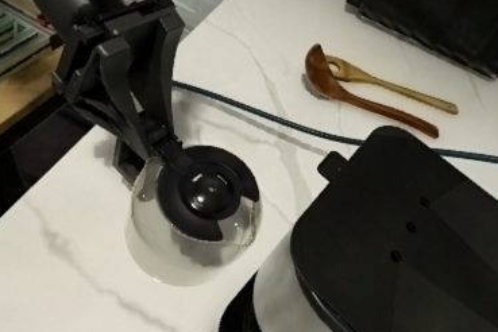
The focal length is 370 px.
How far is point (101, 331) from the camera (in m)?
0.339
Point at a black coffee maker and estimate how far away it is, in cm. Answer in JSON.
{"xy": [441, 328], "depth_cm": 17.1}
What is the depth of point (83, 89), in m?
0.294
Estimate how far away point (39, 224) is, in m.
0.377
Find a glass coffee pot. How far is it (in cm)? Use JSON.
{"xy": [200, 235], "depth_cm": 29.9}
